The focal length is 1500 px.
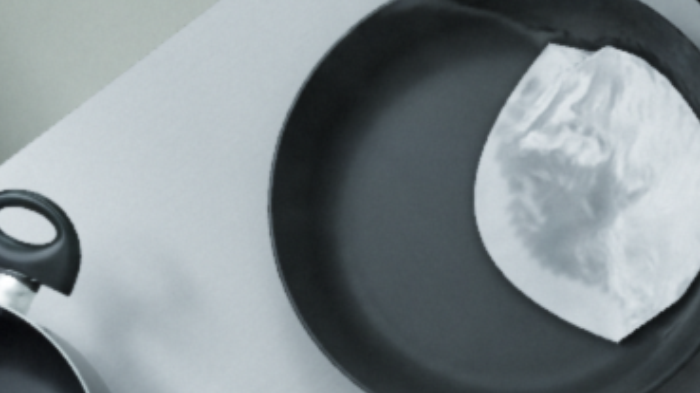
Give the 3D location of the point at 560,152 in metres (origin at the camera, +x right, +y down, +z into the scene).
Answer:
(0.141, -0.029, 0.998)

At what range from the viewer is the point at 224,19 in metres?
1.073

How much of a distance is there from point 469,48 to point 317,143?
0.126 m

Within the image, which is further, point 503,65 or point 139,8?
point 139,8

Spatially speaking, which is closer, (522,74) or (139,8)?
(522,74)

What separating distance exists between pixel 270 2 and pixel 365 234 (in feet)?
0.611

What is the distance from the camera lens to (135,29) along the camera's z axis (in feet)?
6.856

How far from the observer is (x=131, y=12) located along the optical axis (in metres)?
2.097

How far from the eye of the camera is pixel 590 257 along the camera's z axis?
0.977 m

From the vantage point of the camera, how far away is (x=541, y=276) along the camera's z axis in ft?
3.215

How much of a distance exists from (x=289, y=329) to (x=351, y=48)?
0.193 m

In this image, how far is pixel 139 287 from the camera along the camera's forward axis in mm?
1031

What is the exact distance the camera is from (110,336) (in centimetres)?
102.5

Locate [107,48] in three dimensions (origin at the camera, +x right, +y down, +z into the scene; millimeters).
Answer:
(-337, -206, 2088)

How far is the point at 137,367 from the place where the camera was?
1.016m

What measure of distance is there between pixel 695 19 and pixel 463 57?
0.160m

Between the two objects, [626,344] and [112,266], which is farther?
[112,266]
